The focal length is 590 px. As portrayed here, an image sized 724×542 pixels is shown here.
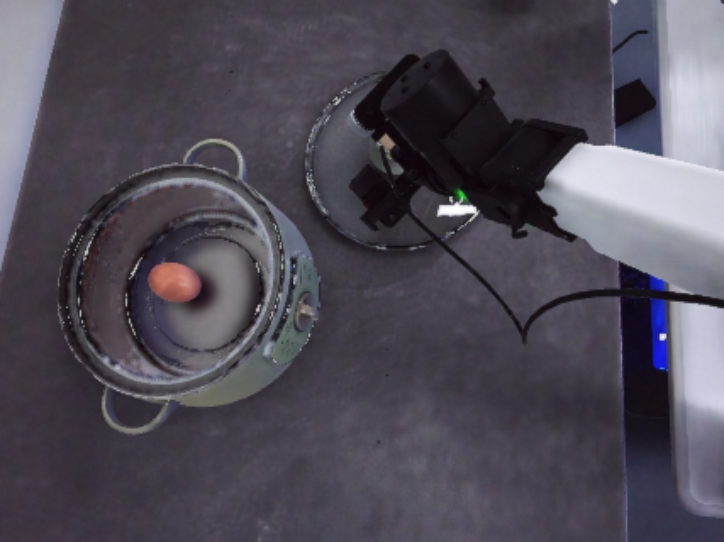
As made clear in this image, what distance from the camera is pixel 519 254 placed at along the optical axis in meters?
0.665

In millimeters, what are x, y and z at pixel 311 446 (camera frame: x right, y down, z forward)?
(-56, 195, 656)

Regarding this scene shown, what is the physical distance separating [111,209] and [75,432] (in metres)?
0.282

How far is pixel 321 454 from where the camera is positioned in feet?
2.138

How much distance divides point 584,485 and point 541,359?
13.3cm

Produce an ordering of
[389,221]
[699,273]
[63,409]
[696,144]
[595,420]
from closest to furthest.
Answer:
[699,273] < [389,221] < [595,420] < [696,144] < [63,409]

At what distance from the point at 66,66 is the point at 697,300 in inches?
33.98

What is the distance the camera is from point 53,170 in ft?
2.639

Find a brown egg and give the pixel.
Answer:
[185, 280]

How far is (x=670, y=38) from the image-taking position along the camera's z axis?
2.262 ft

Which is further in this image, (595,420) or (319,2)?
(319,2)

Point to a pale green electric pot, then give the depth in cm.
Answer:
(245, 261), 66.8 cm

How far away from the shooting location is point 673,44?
0.687m

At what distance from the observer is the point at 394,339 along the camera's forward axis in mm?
668

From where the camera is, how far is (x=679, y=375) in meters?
0.601

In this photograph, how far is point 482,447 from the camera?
623mm

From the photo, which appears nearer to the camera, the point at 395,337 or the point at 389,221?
the point at 389,221

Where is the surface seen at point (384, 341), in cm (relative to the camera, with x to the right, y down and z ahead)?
(2.5, 8.0, 66.9)

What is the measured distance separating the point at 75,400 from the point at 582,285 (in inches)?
24.04
